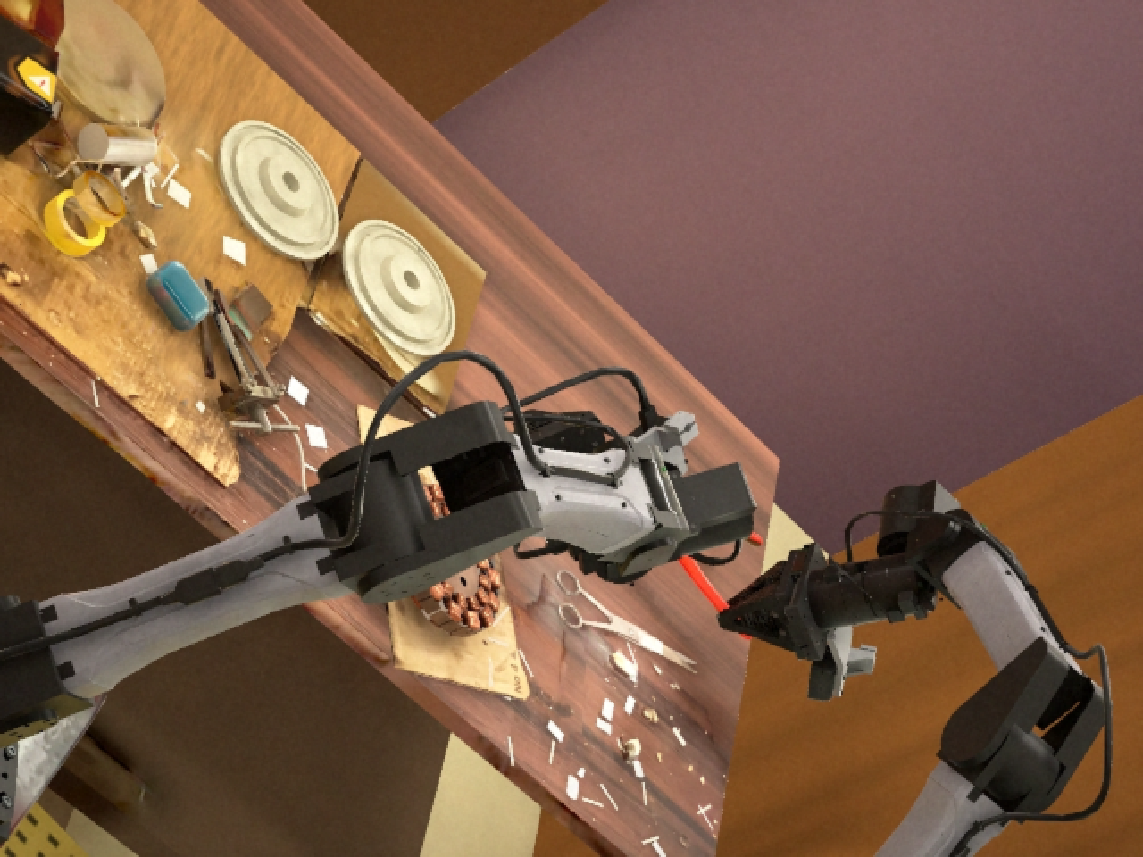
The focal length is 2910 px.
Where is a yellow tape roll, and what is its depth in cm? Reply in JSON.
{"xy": [54, 222], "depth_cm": 228.7}
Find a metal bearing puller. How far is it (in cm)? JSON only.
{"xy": [250, 400], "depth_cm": 236.2}
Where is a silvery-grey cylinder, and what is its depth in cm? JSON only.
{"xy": [108, 141], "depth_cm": 234.4}
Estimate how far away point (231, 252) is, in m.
2.450
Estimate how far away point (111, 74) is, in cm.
242.6
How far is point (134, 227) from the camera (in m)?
2.370
